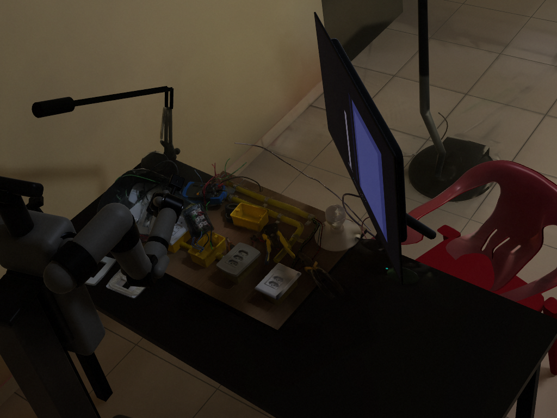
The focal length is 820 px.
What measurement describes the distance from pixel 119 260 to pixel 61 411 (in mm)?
431

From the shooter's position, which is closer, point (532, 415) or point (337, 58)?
point (337, 58)

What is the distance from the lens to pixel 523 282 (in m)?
2.782

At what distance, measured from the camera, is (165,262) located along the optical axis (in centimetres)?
218.1

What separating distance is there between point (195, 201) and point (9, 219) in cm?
89.2

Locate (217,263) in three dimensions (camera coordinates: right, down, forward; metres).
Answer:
(-0.180, 0.162, 2.420)

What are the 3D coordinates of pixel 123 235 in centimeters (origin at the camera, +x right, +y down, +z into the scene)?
(-36.4, 6.3, 191.4)

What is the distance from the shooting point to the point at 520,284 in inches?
109.24

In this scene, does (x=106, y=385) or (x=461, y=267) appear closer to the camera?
(x=461, y=267)

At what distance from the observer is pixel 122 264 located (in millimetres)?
2022

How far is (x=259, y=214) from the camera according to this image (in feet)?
8.543

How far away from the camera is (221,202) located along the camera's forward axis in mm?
2656

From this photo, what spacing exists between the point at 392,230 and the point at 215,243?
0.703m

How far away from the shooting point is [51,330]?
78.51 inches

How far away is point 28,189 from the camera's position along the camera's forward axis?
5.862 feet

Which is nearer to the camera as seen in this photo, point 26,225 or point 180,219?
point 26,225

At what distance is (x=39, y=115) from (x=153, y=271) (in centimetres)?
67.8
